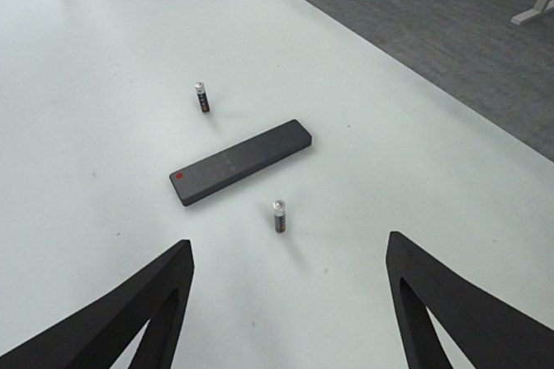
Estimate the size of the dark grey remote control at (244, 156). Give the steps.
Actual span ≈ 15.0 cm
Opposite edges: (175, 191), (303, 127)
Apparent span = √((303 − 175)² + (191 − 127)²) = 143 px
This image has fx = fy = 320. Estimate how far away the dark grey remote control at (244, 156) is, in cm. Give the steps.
Depth = focal length × actual span / apparent span = 320 × 15.0 / 143 = 33.6 cm
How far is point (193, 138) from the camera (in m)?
0.370
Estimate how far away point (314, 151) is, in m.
0.363
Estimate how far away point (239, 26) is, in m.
0.550
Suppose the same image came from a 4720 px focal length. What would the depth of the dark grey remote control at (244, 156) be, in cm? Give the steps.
Depth = focal length × actual span / apparent span = 4720 × 15.0 / 143 = 495.1 cm
